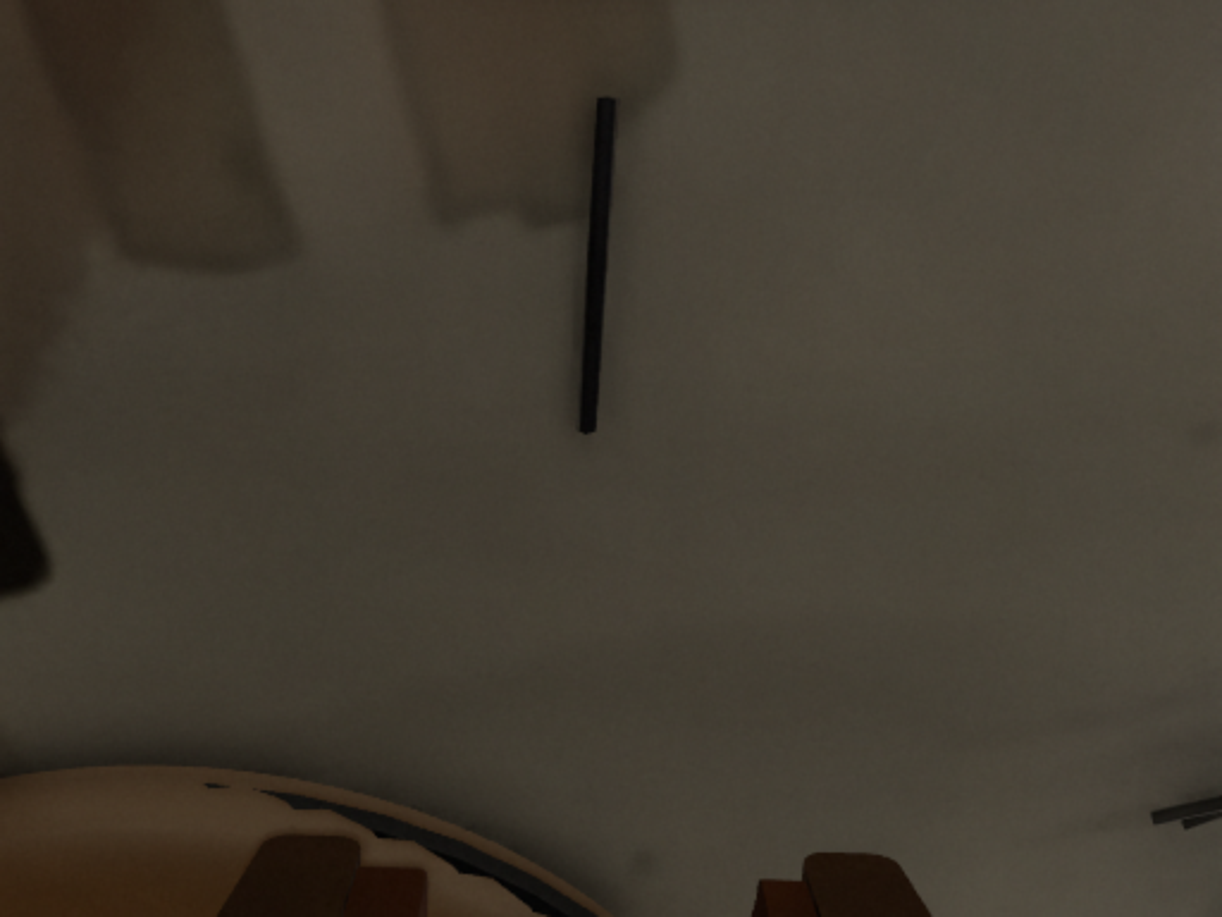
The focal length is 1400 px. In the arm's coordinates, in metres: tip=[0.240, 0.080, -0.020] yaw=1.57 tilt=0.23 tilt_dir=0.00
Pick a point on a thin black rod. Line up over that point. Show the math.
Thin black rod: at (585, 416)
Going straight down, the gripper lands at: (581, 412)
Error right in the picture ~ 0.000 m
Error up in the picture ~ 0.000 m
Picture right, in the arm's axes = (cos(yaw), sin(yaw)) = (cos(1.57), sin(1.57)) = (0.001, 1.000)
Picture up, in the arm's axes = (-sin(yaw), cos(yaw)) = (-1.000, 0.001)
Move = error right * picture right + error up * picture up = 0.000 * (0.001, 1.000) + 0.000 * (-1.000, 0.001) = (0.000, 0.000) m
Target = tip + move = (0.240, 0.080) + (0.000, 0.000) = (0.240, 0.080) m
Length of the move = sqrt(0.000**2 + 0.000**2) = 0.000 m
Already lined up (within 0.02 m)? 0.000 < 0.02, so yes
